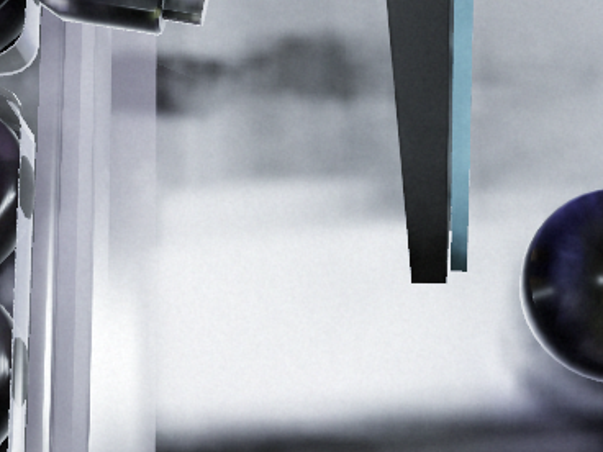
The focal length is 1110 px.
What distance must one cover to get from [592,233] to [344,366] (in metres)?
0.046

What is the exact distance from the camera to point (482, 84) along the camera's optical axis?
19.6 centimetres

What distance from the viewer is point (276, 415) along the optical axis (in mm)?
183

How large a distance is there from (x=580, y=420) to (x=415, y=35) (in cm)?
8.3

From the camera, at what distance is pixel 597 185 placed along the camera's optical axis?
0.188 m

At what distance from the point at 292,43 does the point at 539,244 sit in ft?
0.200

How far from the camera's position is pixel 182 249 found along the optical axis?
7.69 inches

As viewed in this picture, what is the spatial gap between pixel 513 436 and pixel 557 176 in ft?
0.148

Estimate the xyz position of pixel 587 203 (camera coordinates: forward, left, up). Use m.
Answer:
(0.178, -0.046, 0.004)

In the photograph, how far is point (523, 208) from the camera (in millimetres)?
188

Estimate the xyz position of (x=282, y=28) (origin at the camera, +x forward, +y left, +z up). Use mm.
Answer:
(206, 3, 36)

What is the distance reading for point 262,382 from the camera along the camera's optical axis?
0.186 metres

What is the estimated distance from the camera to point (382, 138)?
0.643 feet

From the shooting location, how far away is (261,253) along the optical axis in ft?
0.633

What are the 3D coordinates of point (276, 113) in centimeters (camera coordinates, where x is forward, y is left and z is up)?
(20.1, 0.5, 2.0)

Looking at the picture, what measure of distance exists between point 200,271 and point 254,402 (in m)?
0.025

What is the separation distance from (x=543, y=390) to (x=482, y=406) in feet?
0.033

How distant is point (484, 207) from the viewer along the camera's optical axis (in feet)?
0.621
